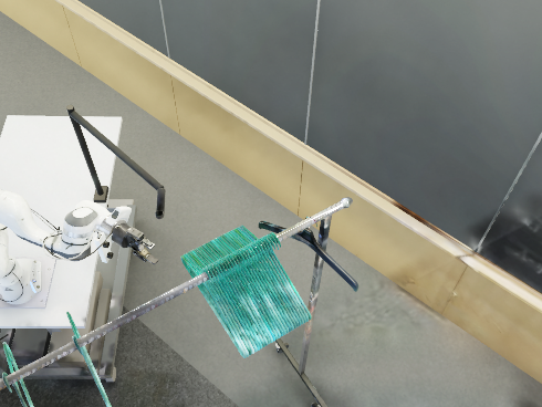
Q1. Find the distance between the green hanger located at x=243, y=353 and the camera. In feet, please. Number only.
A1. 5.9

Q2. Which is the more distant of pixel x=206, y=252 and the silver clothes rail located at x=300, y=367?
A2. silver clothes rail located at x=300, y=367

Q3. Could you work out the distance between pixel x=157, y=61 and the green hanger located at x=243, y=353? In feet, please. Number only.
A3. 7.7

Q4. Can you tell me which is farther away, pixel x=337, y=136 or the black hanger located at x=310, y=241?
A4. pixel x=337, y=136

